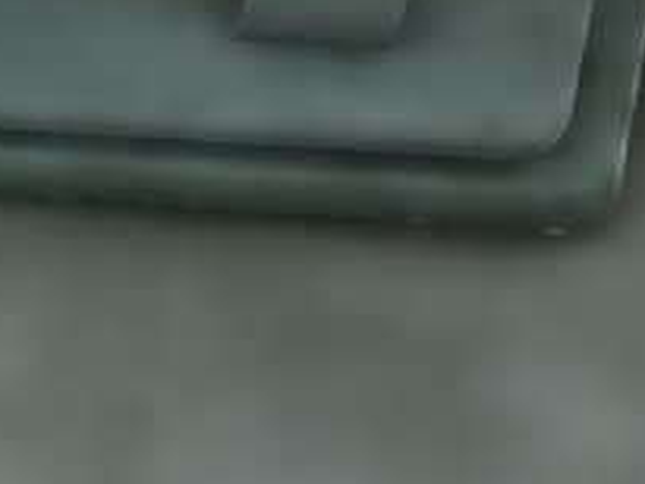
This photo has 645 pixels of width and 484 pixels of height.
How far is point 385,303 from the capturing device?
103.4 centimetres

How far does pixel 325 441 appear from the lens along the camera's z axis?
0.996 meters

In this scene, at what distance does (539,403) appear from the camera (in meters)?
1.006

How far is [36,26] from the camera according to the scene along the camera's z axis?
42.36 inches

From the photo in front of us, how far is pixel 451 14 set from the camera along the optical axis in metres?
1.079

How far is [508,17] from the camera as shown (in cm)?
107.8

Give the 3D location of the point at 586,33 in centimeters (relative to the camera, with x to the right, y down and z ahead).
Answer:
(6.3, -5.0, 109.3)

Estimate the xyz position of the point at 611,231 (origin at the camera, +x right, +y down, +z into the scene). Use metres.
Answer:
(0.066, -0.003, 1.054)

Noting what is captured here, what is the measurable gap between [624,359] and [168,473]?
0.350 feet

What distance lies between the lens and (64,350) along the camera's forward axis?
1.021 meters

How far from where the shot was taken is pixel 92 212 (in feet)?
3.479

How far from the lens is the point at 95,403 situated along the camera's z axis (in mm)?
1006

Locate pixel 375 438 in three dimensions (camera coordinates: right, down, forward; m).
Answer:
(0.012, 0.043, 0.997)
